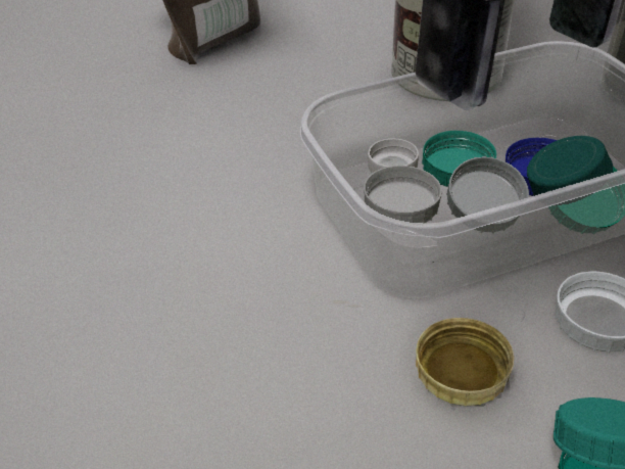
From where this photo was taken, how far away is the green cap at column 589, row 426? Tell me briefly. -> 28.5 cm from the camera.
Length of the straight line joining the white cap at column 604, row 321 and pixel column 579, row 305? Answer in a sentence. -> It comes to 1.3 cm.
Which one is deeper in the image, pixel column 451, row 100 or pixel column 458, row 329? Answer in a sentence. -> Pixel column 458, row 329 is further away.
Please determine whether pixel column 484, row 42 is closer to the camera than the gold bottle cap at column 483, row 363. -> Yes.
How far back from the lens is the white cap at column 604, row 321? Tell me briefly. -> Estimated at 35.5 cm.
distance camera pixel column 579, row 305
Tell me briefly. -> Somewhere near 36.3 cm.
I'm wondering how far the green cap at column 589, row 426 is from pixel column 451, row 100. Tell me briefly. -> Best guess: 13.2 cm.
